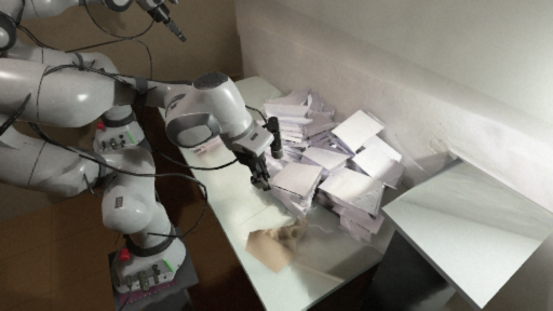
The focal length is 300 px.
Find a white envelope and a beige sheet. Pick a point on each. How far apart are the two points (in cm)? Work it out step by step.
White envelope: pixel (358, 127), depth ≈ 118.8 cm
Beige sheet: pixel (270, 245), depth ≈ 102.4 cm
Difference across the image ≈ 53.2 cm
Depth difference = 118.8 − 102.4 = 16.4 cm
Straight-line distance = √(difference across the image² + depth difference²) = √(53.2² + 16.4²) = 55.7 cm
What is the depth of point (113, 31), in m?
1.664
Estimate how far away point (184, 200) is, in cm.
213.4
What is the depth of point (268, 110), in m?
1.365
